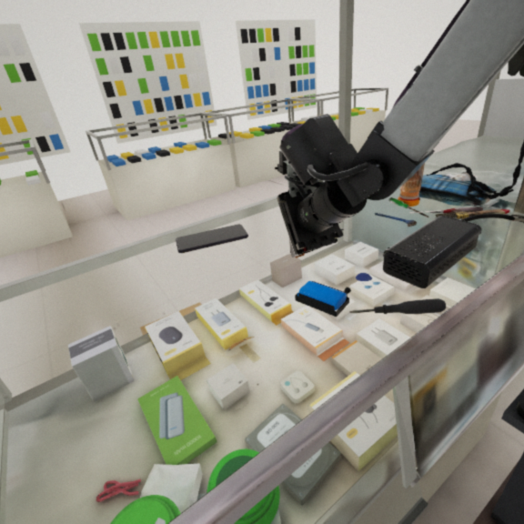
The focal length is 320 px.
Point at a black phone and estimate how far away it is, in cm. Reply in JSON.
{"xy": [239, 233], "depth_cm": 75.9}
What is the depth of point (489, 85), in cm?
155.6
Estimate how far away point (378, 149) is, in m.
0.336
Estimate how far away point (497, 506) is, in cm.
48.7
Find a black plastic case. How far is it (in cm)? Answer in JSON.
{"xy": [439, 250], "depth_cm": 53.9}
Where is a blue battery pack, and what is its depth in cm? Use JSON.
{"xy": [312, 292], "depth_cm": 51.3}
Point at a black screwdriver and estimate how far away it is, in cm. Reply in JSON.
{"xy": [412, 309], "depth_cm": 47.0}
